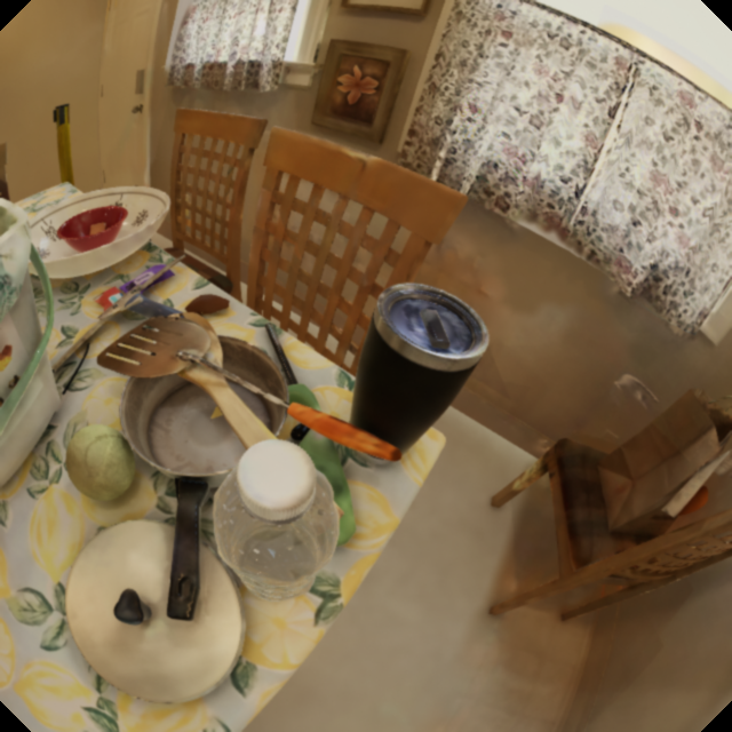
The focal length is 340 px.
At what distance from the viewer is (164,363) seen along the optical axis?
0.939 ft

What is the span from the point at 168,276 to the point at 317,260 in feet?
0.917

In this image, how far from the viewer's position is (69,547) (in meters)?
0.190

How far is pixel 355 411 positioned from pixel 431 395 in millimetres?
86

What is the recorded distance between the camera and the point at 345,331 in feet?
2.104

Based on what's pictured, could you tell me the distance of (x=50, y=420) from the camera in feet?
0.849

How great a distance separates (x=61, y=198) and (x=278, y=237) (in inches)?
29.07

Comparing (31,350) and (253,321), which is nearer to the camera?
(31,350)

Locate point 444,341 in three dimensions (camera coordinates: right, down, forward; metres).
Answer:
(0.054, -0.017, 0.232)

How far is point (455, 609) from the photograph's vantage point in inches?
34.11

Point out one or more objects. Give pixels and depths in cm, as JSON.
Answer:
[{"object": "paper bag", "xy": [649, 475], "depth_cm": 62.5}, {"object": "chair", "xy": [225, 127], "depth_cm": 76.9}, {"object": "slotted metal spatula", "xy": [175, 345], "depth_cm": 30.2}, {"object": "black tumbler", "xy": [419, 367], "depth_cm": 22.3}]

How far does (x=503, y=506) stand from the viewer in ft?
3.855

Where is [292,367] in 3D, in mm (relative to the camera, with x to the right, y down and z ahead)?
(-88, 2, 401)

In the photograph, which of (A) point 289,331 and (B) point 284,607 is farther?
(A) point 289,331

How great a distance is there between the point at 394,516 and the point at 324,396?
154 millimetres

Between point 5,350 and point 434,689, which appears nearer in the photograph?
point 5,350

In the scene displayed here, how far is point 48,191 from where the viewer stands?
650mm

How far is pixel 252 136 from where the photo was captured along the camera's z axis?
2.365ft
